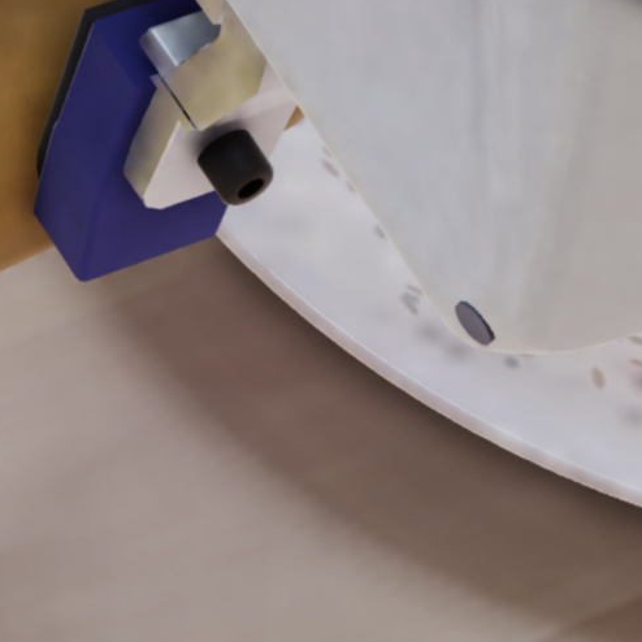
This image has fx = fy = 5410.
Prompt: depth from camera for pixel 523,359
Round it. Tell me briefly.
Response: About 69 cm from the camera.

Prompt: Has pixel 560,425 got more than 100 cm of space between it and the camera? Write 1 for yes and 0 for no.
Response: 0

Prompt: Order pixel 365,33 and pixel 335,274 by distance to the camera: which is closest? Answer in a sentence.
Response: That would be pixel 365,33.

Prompt: Tell me the distance from the camera to pixel 272,289. Round it. Tell me briefly.
Response: 70 cm or so.

Prompt: Between pixel 335,274 and pixel 99,155, what's the distance? Round it. Tell me briefly.
Response: approx 13 cm

Prompt: How far do you reckon pixel 523,359 is from pixel 272,289? Round it. Tell me briefly.
Response: Roughly 3 cm.

Prompt: What's the z-distance of pixel 99,155 from the camera? Round it. Tell me briefly.
Response: 57 cm.

Prompt: Say the depth of pixel 497,286. Round it. Answer in a sentence.
Response: It's roughly 50 cm from the lens.

